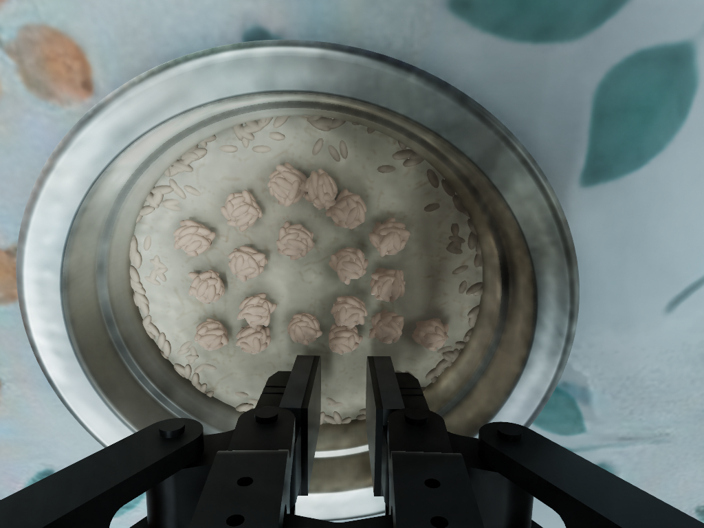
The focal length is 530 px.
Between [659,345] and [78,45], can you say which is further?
[659,345]

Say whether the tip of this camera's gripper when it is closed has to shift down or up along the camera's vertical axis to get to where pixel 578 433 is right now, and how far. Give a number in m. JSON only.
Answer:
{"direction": "down", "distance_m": 0.025}

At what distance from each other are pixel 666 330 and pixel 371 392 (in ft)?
0.357

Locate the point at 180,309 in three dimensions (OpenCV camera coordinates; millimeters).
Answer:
(-50, 13, 154)

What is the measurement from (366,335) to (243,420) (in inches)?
2.20

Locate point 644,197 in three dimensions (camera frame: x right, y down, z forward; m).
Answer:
(0.086, -0.020, 0.155)

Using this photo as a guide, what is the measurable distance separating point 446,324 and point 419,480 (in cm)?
7.4

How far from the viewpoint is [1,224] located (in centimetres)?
15.9

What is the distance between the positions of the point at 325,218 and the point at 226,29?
0.178ft

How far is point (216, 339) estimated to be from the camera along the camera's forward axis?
0.152 meters

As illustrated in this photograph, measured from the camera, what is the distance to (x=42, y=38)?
13.6 cm

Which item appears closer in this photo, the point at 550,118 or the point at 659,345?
the point at 550,118

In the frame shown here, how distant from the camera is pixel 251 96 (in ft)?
0.351

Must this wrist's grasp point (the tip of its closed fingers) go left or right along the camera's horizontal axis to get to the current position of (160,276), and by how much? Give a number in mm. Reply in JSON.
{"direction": "left", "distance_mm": 51}

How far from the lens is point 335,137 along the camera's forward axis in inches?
5.17

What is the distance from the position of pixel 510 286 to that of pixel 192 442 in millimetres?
86

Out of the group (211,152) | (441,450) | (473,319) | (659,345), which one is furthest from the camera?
(659,345)

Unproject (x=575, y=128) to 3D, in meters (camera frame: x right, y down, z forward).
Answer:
(0.062, -0.037, 0.146)

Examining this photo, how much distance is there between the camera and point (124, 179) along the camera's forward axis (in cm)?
12.5

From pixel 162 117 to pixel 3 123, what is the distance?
0.069 metres

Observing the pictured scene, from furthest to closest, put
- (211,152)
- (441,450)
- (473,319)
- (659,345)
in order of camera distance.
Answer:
(659,345) > (473,319) > (211,152) > (441,450)

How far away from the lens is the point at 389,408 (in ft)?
0.391

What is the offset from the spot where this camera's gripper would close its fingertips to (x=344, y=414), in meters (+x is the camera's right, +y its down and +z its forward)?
(0.000, 0.011, 0.021)

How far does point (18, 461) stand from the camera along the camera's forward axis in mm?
202

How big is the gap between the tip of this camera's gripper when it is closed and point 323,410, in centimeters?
2.4

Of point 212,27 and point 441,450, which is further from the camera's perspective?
point 212,27

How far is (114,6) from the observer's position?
13.3 cm
